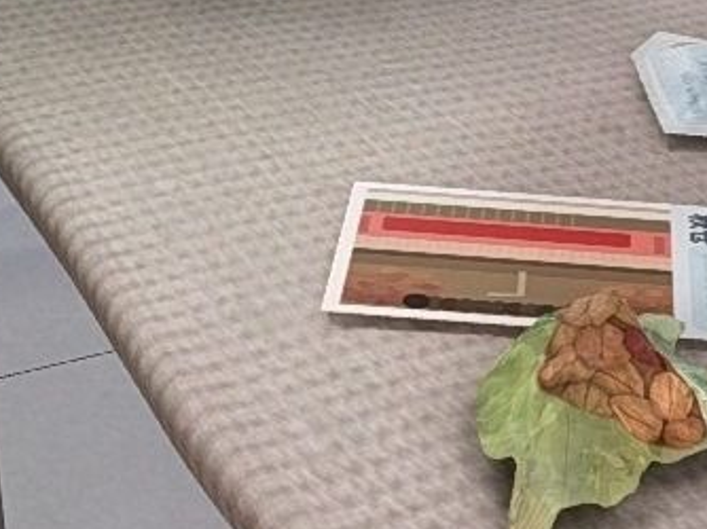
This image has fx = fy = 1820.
Q: Check the photo: how much farther is point (x=185, y=128) than point (x=602, y=445)? A rough figure will do.
A: 0.22 m
Q: How much extra depth does point (x=581, y=73) have over point (x=265, y=314)? A rough figure will do.
A: 0.18 m
Q: Find the distance between the card at pixel (x=418, y=263) and the camera. A rough figure will do.
A: 0.61 m
